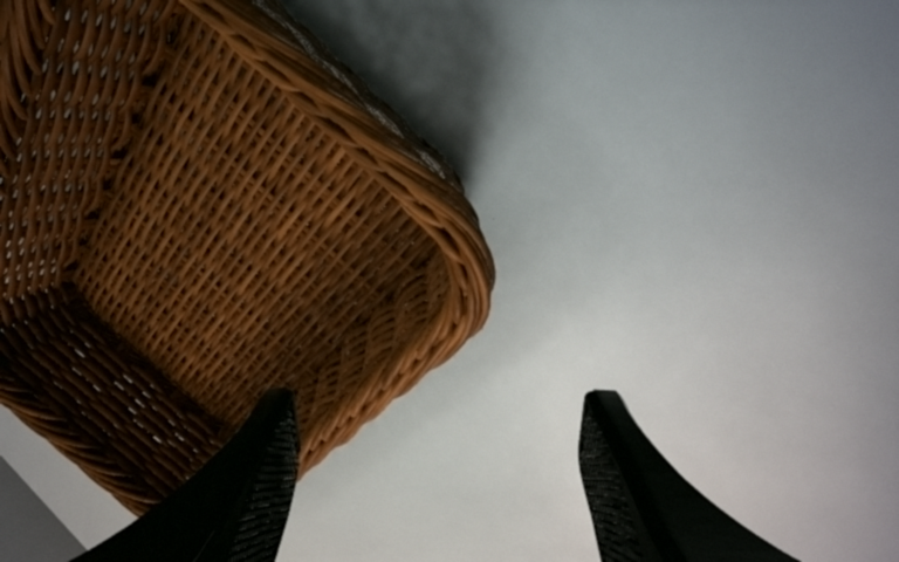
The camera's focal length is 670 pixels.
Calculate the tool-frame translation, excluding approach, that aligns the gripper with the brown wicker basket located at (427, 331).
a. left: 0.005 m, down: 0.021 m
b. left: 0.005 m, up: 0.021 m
a
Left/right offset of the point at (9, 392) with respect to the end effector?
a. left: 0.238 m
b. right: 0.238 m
a
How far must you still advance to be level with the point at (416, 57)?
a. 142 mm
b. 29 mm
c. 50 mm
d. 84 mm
a
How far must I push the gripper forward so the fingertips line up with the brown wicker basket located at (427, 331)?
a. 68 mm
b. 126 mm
a
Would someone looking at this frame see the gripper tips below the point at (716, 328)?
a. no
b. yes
b
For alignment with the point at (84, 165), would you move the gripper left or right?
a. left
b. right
a
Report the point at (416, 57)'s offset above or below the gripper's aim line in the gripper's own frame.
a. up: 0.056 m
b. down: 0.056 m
a
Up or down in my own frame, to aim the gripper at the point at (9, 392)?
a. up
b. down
b
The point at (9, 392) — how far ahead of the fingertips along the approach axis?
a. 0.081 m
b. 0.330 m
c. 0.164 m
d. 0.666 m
c
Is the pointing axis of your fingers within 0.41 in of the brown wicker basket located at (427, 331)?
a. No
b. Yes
a
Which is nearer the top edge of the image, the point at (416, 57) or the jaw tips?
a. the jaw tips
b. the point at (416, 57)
b
